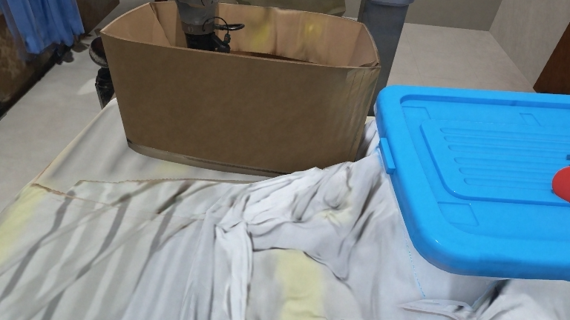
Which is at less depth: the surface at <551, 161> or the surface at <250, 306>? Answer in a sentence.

It looks like the surface at <250, 306> is nearer.

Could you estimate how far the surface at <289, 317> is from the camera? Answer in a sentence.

It's about 62.7 cm away.

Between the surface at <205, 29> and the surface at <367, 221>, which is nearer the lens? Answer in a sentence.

The surface at <367, 221> is nearer.

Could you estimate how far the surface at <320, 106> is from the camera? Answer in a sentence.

I'd say 77.3 cm.

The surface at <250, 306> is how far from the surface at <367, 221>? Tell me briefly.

Close to 26.4 cm.

